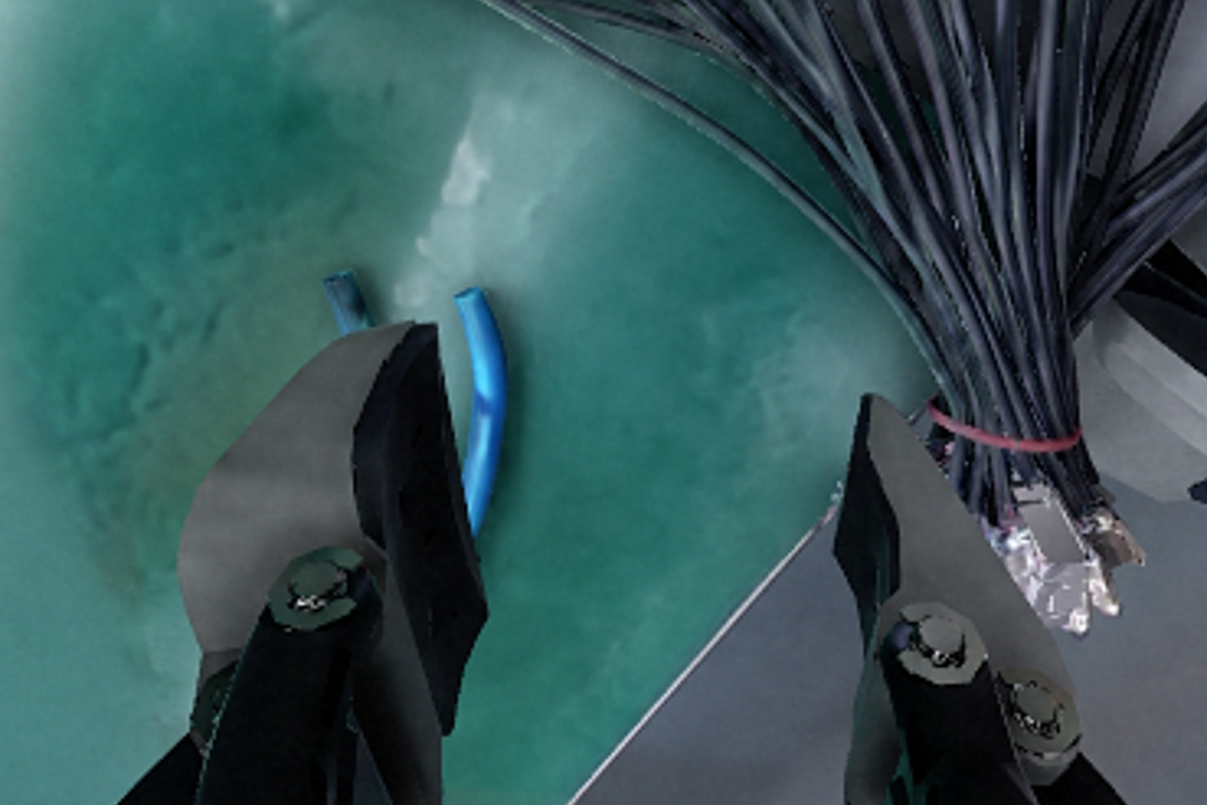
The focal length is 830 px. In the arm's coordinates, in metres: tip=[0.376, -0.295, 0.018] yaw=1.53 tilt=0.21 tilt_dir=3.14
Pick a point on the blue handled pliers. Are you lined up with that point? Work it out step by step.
Blue handled pliers: at (489, 397)
Going straight down, the gripper lands at: (680, 183)
Error right in the picture ≈ -0.057 m
Error up in the picture ≈ -0.064 m
Picture right, in the arm's axes = (cos(yaw), sin(yaw)) = (cos(1.53), sin(1.53)) = (0.041, 0.999)
Picture up, in the arm's axes = (-sin(yaw), cos(yaw)) = (-0.999, 0.041)
Move = error right × picture right + error up × picture up = -0.057 × (0.041, 0.999) + (-0.064) × (-0.999, 0.041) = (0.062, -0.060) m
Target = tip + move = (0.376, -0.295) + (0.062, -0.060) = (0.438, -0.355) m
Length of the move = √(0.062² + (-0.060)²) = 0.086 m
Lined up (within 0.02 m)? 0.086 ≥ 0.02, so no
